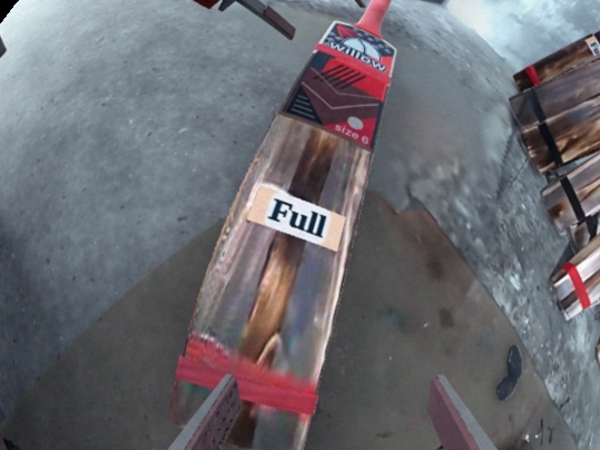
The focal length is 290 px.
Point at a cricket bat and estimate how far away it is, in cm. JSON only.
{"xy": [278, 223], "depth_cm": 23.3}
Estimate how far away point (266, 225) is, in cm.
22.9
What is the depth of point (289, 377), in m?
0.209
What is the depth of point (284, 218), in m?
0.235
